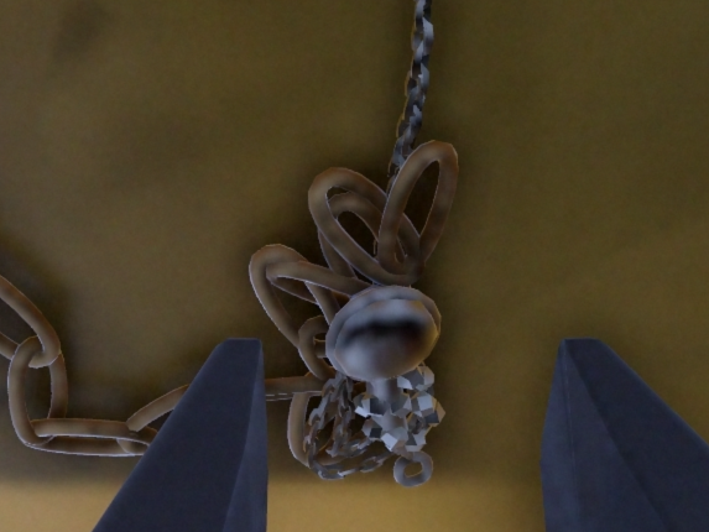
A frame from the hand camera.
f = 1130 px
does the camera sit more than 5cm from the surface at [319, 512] yes
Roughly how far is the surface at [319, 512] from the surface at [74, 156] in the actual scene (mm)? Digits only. 49
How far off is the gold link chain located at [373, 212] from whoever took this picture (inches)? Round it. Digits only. 4
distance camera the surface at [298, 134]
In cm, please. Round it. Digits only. 9
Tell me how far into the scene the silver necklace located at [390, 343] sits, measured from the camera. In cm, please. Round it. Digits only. 9
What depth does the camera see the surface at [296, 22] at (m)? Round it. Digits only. 0.08
